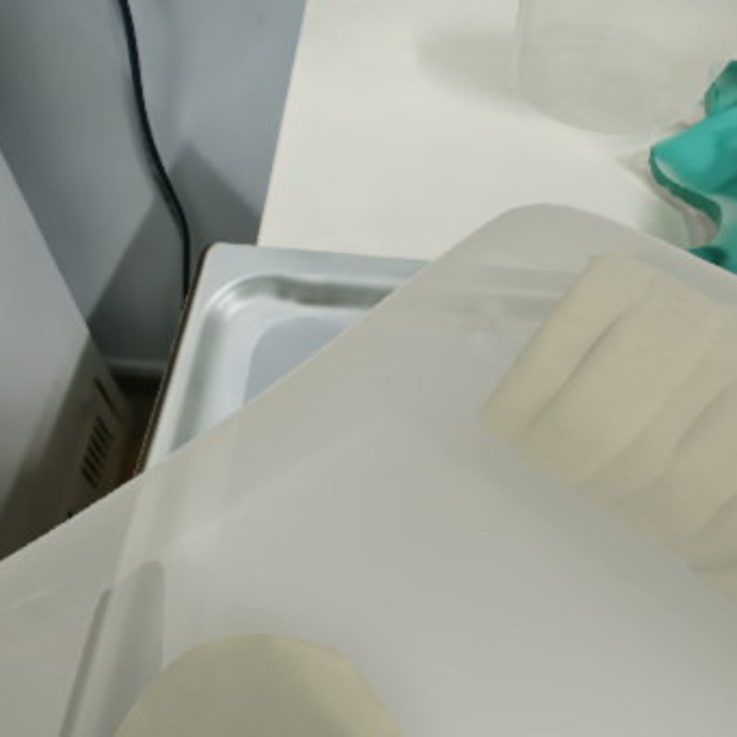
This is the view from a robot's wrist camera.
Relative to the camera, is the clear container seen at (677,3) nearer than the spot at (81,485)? Yep
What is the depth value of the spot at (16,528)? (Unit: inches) 24.3 in or so.
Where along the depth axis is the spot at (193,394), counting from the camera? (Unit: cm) Approximately 13.9 cm.
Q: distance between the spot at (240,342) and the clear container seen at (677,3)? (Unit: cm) The distance is about 21.1 cm.
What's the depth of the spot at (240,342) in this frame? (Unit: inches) I'd estimate 6.5 in.
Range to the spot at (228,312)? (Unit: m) That's 0.163 m.
